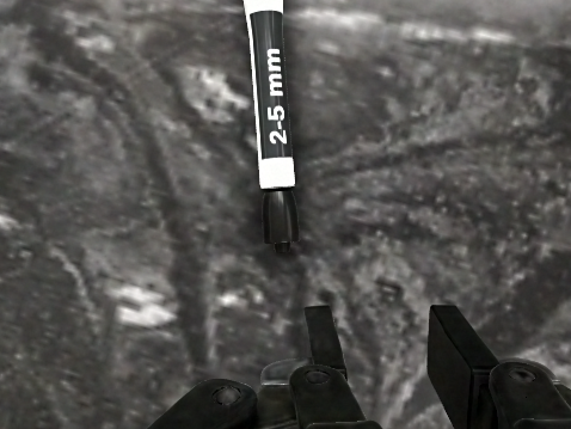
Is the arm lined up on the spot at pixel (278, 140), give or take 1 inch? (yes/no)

no

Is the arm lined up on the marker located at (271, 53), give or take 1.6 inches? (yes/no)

no

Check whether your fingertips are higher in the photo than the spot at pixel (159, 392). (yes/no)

yes

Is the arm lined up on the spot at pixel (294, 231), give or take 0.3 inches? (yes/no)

no

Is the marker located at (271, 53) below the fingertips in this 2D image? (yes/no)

no

